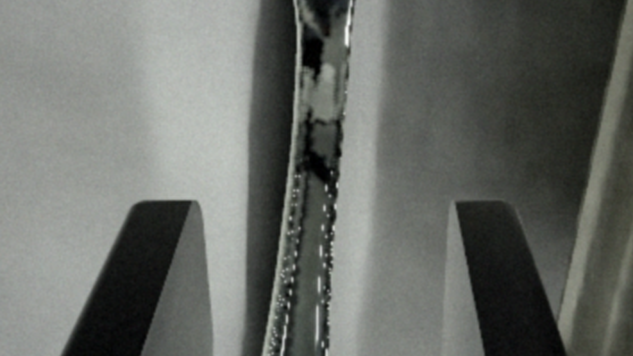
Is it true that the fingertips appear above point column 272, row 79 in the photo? No
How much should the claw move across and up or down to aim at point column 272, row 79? Left by 9 mm, then up by 6 mm
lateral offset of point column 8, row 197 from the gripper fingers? Left by 49 mm
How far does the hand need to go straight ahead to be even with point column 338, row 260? 52 mm
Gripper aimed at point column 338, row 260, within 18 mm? No
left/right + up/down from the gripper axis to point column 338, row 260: Right by 1 mm, then down by 29 mm
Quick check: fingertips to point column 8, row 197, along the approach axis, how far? 37 mm
